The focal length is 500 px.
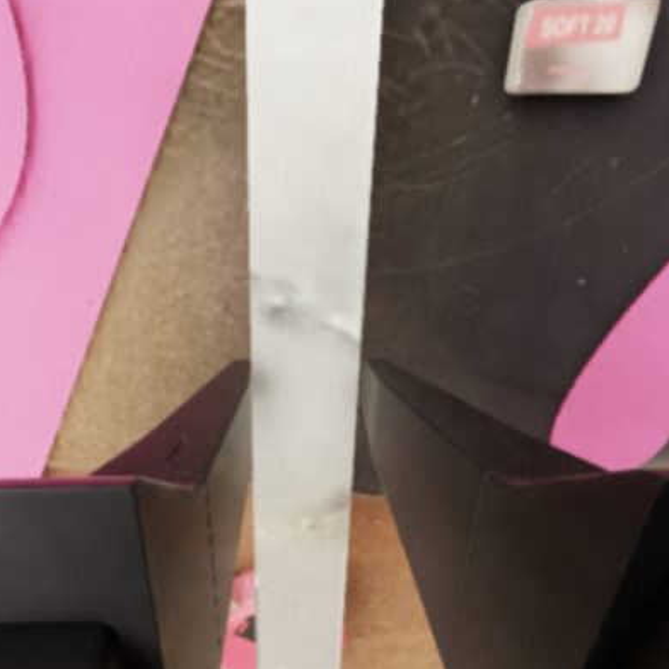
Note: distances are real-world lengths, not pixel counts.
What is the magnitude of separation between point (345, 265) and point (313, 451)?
0.045m

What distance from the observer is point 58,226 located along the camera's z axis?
0.437 feet

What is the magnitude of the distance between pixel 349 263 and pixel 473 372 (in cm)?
9.1

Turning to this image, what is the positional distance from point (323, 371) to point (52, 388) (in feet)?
0.324

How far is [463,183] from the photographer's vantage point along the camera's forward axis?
0.154 metres

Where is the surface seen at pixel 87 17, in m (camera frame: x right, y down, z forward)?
(-0.062, -0.077, 0.117)

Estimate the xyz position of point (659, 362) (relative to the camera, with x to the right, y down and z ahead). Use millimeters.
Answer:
(106, 10, 189)

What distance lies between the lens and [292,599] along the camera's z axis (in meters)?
0.133

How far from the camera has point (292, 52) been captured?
0.298ft

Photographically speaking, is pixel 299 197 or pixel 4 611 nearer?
pixel 4 611

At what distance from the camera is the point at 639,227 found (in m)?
0.169

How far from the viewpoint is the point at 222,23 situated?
125 millimetres

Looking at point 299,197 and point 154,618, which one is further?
point 299,197

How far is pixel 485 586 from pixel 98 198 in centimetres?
12.9

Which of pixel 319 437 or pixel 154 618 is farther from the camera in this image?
pixel 319 437

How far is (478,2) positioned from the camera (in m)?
0.136

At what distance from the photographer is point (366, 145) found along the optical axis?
0.322 ft
